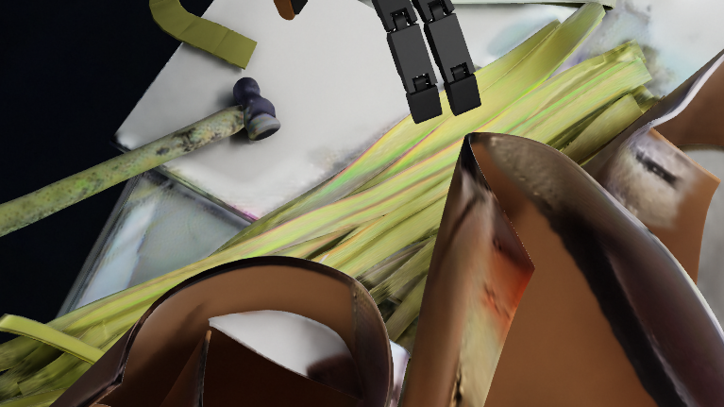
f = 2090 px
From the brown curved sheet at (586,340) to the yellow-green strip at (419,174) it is 0.7 feet.
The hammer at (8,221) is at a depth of 6.2 feet.
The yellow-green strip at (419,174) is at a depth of 6.3 feet.
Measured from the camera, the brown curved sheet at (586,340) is 6.0 feet away.
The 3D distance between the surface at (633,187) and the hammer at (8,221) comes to 1.9 feet.
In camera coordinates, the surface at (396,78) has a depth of 6.5 feet.
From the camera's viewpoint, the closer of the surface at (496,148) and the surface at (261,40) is the surface at (496,148).
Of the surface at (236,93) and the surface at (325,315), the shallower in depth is the surface at (325,315).
